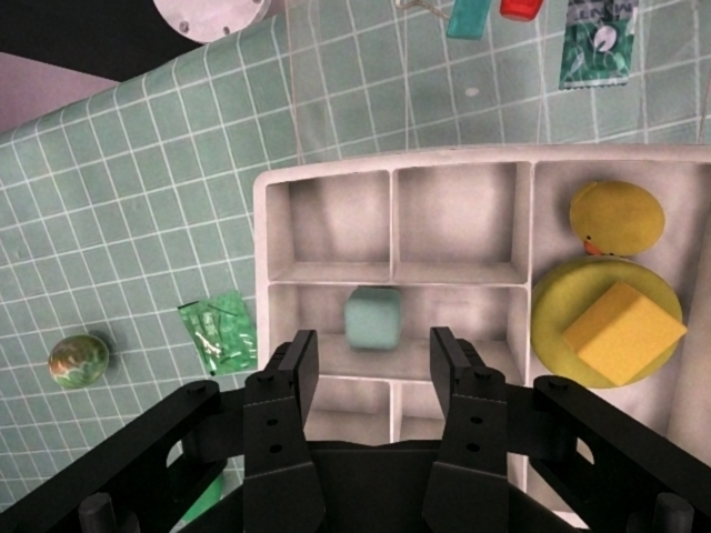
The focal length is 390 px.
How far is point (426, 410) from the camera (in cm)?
22.9
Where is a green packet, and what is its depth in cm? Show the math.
Pixel: (236, 339)
Edges: (207, 298), (240, 370)
Span in the image = √((240 - 207)² + (370 - 298)²) = 79 px
True span ≈ 10.0 cm
Distance from the camera = focal length × true span / span in the image = 390 × 10.0 / 79 = 49.4 cm
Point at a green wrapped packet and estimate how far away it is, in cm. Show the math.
Pixel: (601, 43)
Edges: (564, 41), (631, 49)
Span in the image = √((631 - 564)² + (49 - 41)²) = 67 px
True span ≈ 3.5 cm
Distance from the camera = focal length × true span / span in the image = 390 × 3.5 / 67 = 20.4 cm
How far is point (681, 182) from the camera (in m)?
0.174
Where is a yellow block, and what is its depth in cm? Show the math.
Pixel: (634, 340)
Edges: (589, 365), (655, 303)
Span in the image = √((655 - 589)² + (365 - 303)²) = 91 px
True span ≈ 3.5 cm
Distance from the camera = focal length × true span / span in the image = 390 × 3.5 / 91 = 15.0 cm
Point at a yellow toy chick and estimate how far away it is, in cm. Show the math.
Pixel: (623, 224)
Edges: (617, 181), (617, 256)
Span in the image = 256 - 181 = 75 px
True span ≈ 3.2 cm
Distance from the camera = focal length × true span / span in the image = 390 × 3.2 / 75 = 16.6 cm
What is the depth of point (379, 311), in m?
0.190
